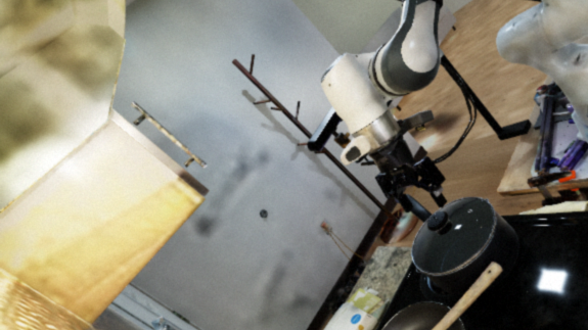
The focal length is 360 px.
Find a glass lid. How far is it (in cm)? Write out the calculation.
Location: (444, 230)
Endpoints: (420, 269), (488, 201)
Size in the image = sqrt((488 - 420)^2 + (269 - 201)^2) = 96 px
Physical size ≈ 20.3 cm
Depth = focal length * physical size / size in the image = 360 * 20.3 / 96 = 76.1 cm
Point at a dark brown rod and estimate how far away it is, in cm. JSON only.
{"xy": [326, 152], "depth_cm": 265.7}
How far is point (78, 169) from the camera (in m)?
0.641
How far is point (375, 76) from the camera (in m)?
0.660
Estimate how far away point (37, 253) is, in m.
0.605
